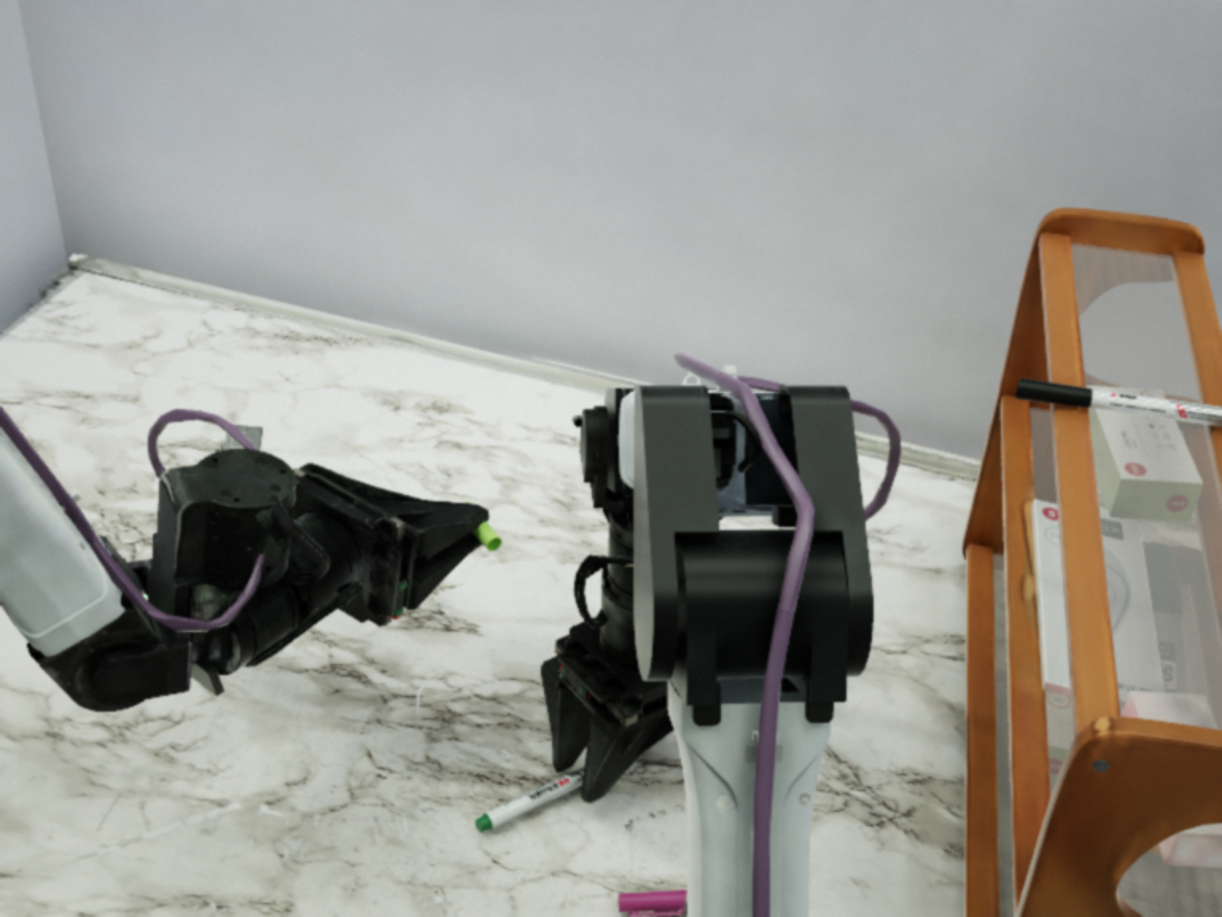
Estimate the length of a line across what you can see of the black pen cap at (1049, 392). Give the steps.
True size ≈ 4.2 cm
Edges: (1016, 388), (1091, 398)
Size in pixels = √((1091 - 1016)² + (398 - 388)²) = 76 px
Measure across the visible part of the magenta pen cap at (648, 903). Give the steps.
True size ≈ 4.1 cm
Edges: (618, 905), (685, 902)
Size in pixels = √((685 - 618)² + (905 - 902)²) = 67 px
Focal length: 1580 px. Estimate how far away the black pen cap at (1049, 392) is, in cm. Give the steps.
Distance = focal length × true size / size in pixels = 1580 × 4.2 / 76 = 87.3 cm
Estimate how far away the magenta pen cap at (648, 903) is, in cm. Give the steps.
Distance = focal length × true size / size in pixels = 1580 × 4.1 / 67 = 96.7 cm
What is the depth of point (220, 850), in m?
0.98
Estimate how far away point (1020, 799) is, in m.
0.83
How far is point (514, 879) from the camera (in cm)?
97.6
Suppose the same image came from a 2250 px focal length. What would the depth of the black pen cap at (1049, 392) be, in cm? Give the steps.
Distance = focal length × true size / size in pixels = 2250 × 4.2 / 76 = 124.3 cm
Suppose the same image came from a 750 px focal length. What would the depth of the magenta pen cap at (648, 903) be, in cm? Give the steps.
Distance = focal length × true size / size in pixels = 750 × 4.1 / 67 = 45.9 cm
